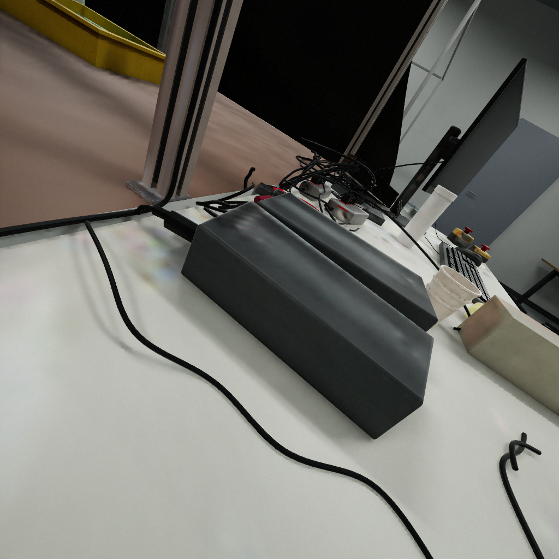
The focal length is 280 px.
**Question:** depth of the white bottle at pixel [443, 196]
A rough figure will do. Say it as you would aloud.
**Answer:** Seventy centimetres

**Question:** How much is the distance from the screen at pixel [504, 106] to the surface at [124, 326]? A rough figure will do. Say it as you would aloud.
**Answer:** One hundred two centimetres

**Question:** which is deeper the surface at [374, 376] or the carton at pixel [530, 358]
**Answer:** The carton at pixel [530, 358]

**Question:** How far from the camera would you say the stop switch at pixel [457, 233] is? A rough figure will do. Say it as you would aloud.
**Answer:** One hundred twenty-six centimetres

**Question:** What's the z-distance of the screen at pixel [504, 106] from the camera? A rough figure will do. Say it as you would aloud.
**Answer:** Seventy-five centimetres

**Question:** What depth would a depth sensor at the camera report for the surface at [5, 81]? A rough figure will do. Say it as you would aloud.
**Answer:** Thirty-nine centimetres

